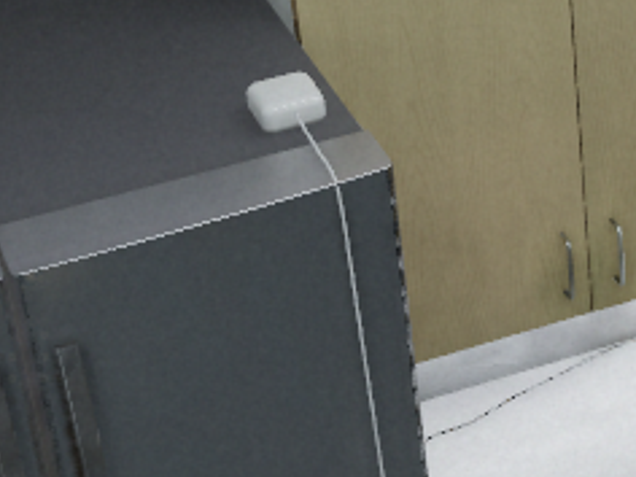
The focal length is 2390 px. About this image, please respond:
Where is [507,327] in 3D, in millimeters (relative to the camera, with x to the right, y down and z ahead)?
(271, 128, 3410)

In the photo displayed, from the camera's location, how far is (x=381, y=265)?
279.9cm

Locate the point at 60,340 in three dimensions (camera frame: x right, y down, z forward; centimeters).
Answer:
(-28.4, 11.3, 269.4)

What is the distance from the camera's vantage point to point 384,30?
3109 mm

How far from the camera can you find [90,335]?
2703 millimetres

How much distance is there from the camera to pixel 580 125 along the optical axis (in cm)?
327.9

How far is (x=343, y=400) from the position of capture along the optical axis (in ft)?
9.422

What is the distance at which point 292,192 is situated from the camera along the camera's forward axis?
8.905ft

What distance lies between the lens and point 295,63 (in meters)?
2.997

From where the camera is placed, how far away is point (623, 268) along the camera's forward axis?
338.4 centimetres

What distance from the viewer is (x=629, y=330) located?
392.9 cm
